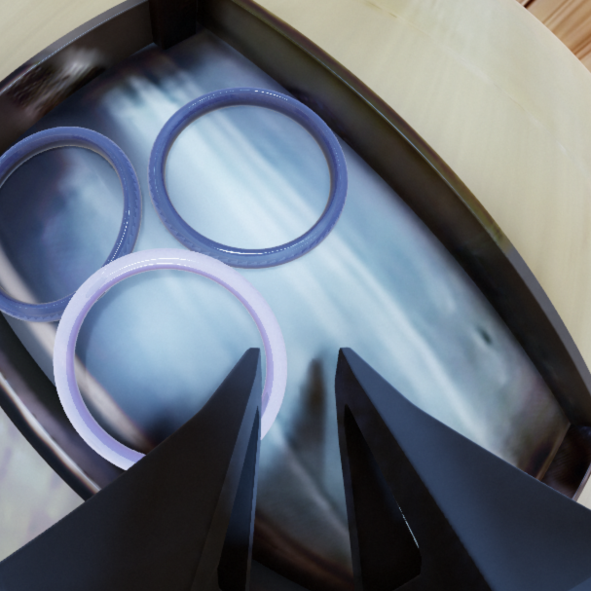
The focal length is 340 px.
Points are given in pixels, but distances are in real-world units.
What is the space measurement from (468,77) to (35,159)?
0.762 ft

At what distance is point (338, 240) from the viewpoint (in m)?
0.118

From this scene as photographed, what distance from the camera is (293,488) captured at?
0.340 ft

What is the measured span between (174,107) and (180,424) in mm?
111

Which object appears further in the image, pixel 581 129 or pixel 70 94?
pixel 581 129

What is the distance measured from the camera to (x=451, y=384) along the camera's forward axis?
122 mm

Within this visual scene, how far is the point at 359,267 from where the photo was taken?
0.389 feet

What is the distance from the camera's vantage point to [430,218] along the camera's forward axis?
123 millimetres

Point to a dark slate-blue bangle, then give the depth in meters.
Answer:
[129, 185], 0.094 meters

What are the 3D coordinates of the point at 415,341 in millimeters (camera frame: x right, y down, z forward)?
(44, 17, 120)

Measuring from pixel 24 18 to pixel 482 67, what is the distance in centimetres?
28.7

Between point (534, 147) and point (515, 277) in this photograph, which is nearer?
point (515, 277)

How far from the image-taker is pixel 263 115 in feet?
0.384

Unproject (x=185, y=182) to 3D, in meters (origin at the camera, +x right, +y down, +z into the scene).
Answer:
(-0.037, -0.038, 0.107)

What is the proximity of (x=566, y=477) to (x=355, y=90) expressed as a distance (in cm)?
20.1

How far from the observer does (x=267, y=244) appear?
4.39 inches

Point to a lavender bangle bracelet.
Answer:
(269, 326)

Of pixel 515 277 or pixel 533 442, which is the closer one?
pixel 515 277

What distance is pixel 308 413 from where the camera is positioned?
108 millimetres
